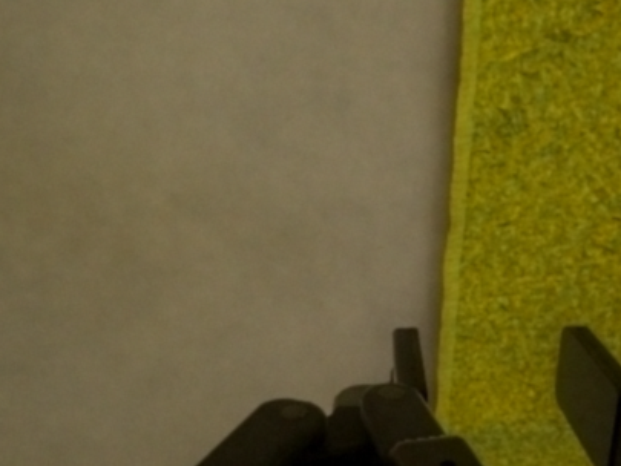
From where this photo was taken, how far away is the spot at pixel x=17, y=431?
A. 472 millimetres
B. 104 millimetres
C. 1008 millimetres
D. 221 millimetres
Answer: D. 221 millimetres
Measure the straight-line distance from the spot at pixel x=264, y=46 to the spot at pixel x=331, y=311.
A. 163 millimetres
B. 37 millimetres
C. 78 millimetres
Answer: C. 78 millimetres
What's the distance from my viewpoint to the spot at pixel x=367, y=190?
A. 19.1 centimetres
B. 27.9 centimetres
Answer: A. 19.1 centimetres
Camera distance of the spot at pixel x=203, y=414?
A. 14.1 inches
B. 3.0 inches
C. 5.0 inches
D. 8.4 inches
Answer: D. 8.4 inches
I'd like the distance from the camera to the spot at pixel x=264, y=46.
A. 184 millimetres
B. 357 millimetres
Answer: A. 184 millimetres
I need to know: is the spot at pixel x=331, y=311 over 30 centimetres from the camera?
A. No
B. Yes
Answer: A. No
